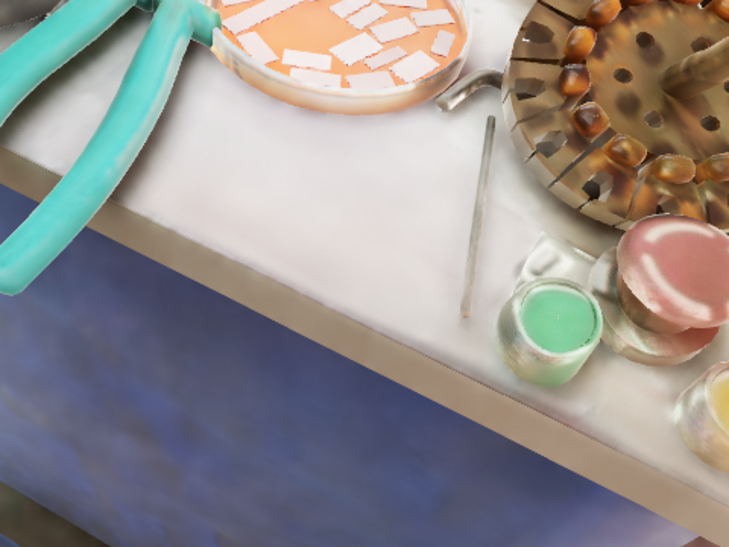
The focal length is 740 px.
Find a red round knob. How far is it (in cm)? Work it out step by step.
Location: (699, 280)
Opposite edges: (608, 346), (722, 231)
Size in pixels = sqrt((722 - 608)**2 + (346 - 231)**2) = 162 px
True size ~ 5.0 cm
Depth = focal length * true size / size in pixels = 740 * 5.0 / 162 = 22.8 cm
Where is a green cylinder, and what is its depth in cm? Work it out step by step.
Location: (558, 335)
Opposite edges: (514, 373), (579, 284)
Size in pixels = sqrt((579 - 514)**2 + (373 - 284)**2) = 110 px
True size ~ 3.3 cm
Depth = focal length * true size / size in pixels = 740 * 3.3 / 110 = 22.2 cm
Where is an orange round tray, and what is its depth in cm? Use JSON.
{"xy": [327, 31], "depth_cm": 29.0}
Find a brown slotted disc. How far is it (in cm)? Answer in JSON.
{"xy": [615, 26], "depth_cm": 25.9}
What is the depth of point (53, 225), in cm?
20.5
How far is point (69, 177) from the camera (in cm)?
21.5
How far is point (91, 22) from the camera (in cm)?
25.9
